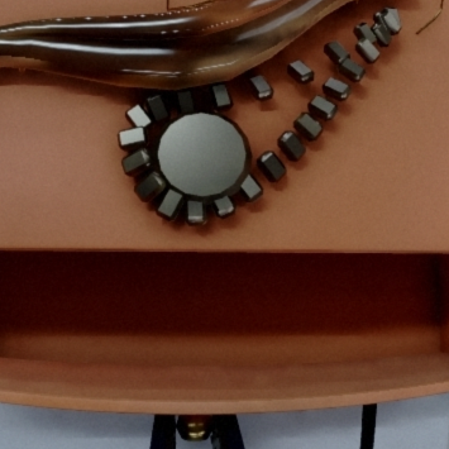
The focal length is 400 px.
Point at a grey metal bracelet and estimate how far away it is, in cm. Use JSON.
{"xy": [187, 172], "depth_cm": 9.8}
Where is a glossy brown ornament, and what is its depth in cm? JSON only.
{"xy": [259, 13], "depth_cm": 9.2}
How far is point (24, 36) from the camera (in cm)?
9.9
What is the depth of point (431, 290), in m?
0.168
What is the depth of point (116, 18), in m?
0.093
